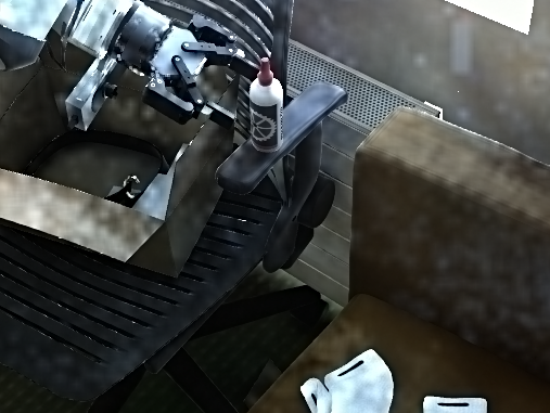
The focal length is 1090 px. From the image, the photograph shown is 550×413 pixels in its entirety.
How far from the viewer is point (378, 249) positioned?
148.2cm

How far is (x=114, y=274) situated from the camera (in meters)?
1.59

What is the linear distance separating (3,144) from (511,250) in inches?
29.56

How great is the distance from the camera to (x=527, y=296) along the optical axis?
135.7 cm

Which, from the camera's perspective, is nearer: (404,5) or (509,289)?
(509,289)

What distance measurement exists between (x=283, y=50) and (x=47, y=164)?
502mm

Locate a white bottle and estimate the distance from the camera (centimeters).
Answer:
(260, 126), 129.5 centimeters

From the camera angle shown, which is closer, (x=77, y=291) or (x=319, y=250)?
(x=77, y=291)

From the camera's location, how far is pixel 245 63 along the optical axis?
1.31 meters

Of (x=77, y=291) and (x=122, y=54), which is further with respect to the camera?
(x=77, y=291)

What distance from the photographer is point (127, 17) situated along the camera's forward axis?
1.25 meters

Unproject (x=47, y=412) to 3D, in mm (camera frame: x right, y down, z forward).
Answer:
(-407, 368, 1944)

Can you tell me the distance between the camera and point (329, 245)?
175.8cm

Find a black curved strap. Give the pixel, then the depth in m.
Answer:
(100, 137), 1.714 m

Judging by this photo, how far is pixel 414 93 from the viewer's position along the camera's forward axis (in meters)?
1.59

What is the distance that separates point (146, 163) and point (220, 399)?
0.42 m

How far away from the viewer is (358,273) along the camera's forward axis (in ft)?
5.06

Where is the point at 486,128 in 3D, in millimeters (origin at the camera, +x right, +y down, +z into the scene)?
(296, -109, 1542)

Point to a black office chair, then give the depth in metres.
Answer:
(267, 195), 1.646 metres

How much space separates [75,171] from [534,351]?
0.74m
